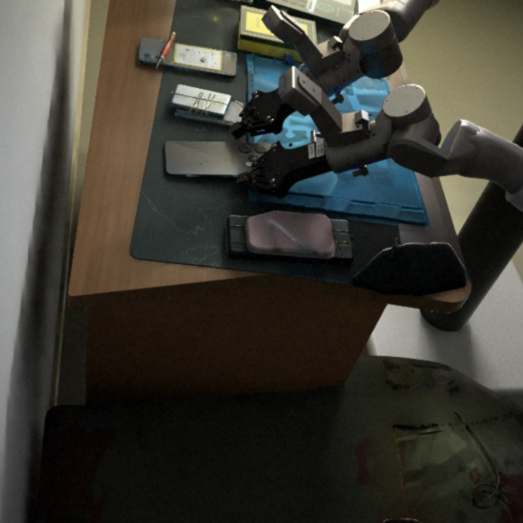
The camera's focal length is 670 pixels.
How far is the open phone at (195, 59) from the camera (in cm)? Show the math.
Real size ≈ 17.1 cm
Opposite edges: (139, 50), (236, 66)
Size in the image = √((236 - 139)² + (66 - 50)²) = 98 px
Depth = focal length × real size / size in the image = 670 × 17.1 / 98 = 116.9 cm
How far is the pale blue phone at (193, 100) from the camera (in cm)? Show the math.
Real size ≈ 9.1 cm
Opposite edges: (173, 96), (228, 108)
Size in the image = √((228 - 173)² + (108 - 96)²) = 56 px
Depth = focal length × real size / size in the image = 670 × 9.1 / 56 = 108.9 cm
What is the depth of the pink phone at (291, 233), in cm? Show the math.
Real size ≈ 12.5 cm
Opposite edges: (246, 230), (333, 237)
Size in the image = √((333 - 246)² + (237 - 230)²) = 87 px
Depth = focal length × real size / size in the image = 670 × 12.5 / 87 = 96.3 cm
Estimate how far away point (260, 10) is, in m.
1.312
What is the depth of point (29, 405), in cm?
103.2
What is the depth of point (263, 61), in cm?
126.0
